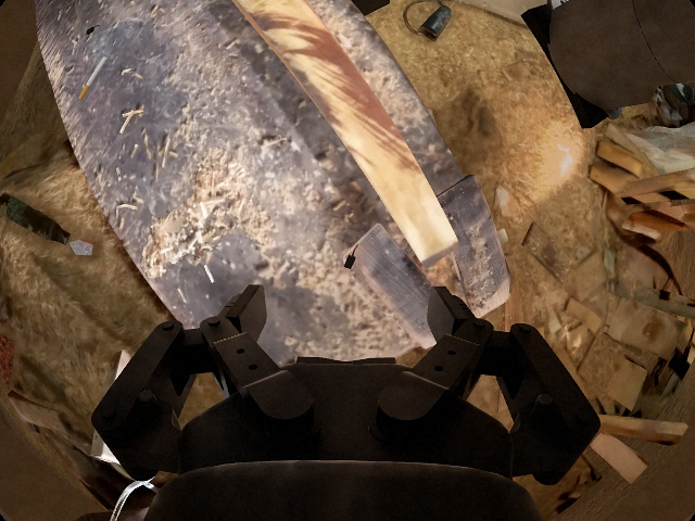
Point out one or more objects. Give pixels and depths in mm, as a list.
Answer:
- wooden offcuts (607, 443): 573 mm
- long yellow wooden plank (384, 173): 236 mm

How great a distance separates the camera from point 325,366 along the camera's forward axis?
84 millimetres

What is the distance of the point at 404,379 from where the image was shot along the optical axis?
0.067 m

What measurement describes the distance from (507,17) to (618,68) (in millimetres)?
852

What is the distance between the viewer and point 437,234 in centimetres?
25.3

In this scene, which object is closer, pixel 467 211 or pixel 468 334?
pixel 468 334

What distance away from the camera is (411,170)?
0.773ft

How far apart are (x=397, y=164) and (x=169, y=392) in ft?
0.727

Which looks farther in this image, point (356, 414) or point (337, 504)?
point (356, 414)

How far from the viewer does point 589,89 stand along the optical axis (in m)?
0.231

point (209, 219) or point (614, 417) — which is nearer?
point (209, 219)

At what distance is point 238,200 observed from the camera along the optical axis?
0.313 metres

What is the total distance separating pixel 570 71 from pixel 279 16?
1.075ft

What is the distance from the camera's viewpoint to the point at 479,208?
0.309 meters

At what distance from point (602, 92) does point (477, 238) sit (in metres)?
0.255

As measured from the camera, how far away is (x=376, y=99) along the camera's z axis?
0.217 metres

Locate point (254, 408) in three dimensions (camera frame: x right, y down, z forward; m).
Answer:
(-0.022, 0.035, 0.061)

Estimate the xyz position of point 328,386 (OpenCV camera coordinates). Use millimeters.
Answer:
(-5, 34, 76)
